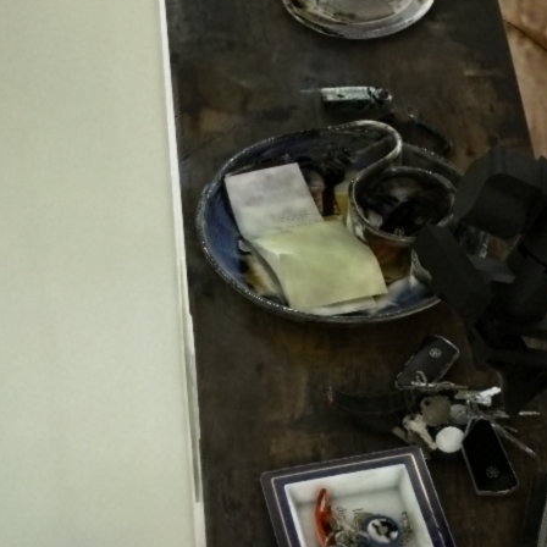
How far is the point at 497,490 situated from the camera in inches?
84.25

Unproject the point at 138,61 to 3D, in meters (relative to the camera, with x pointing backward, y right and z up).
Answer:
(-1.156, -0.063, 0.099)

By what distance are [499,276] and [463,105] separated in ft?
1.58

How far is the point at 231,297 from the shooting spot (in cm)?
233.8

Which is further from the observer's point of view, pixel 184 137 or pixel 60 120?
pixel 184 137

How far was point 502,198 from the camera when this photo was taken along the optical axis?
80.44 inches

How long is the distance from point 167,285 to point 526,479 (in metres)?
0.96

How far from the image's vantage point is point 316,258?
232.8 cm

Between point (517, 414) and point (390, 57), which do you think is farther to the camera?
point (390, 57)

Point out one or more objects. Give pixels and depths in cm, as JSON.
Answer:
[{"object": "keys", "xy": [438, 352], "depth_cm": 226.0}, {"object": "pale yellow paper", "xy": [313, 276], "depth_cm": 231.6}, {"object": "round blue key fob", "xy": [371, 530], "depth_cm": 209.8}, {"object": "square tray", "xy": [408, 482], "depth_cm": 213.5}, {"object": "white paper", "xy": [250, 198], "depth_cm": 239.1}]

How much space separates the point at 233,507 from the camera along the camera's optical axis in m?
2.15

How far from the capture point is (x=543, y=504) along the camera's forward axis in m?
2.12

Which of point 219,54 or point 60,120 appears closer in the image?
point 60,120

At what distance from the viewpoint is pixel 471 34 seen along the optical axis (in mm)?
2616

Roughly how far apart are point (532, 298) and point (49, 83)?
0.99m

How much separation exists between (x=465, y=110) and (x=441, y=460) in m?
0.48

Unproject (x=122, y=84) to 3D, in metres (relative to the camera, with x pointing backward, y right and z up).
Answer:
(-1.164, -0.071, 0.089)

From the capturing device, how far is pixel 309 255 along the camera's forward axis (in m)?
2.33
